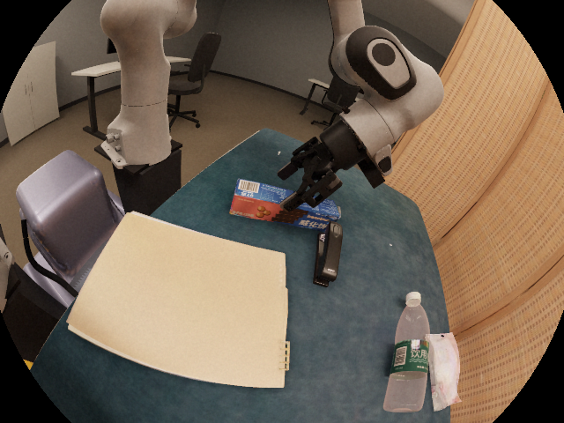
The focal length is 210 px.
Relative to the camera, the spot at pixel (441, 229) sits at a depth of 78.3 cm.
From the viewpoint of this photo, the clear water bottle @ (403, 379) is 18.5 cm away.
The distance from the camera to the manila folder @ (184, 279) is 25.6 cm.
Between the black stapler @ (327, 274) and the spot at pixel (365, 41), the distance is 33.5 cm.
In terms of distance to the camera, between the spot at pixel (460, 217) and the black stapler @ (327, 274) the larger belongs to the spot at pixel (460, 217).
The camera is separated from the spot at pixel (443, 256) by 73.9 cm.
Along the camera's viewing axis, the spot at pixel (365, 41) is 18.0 cm out.
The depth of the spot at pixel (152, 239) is 27.9 cm.
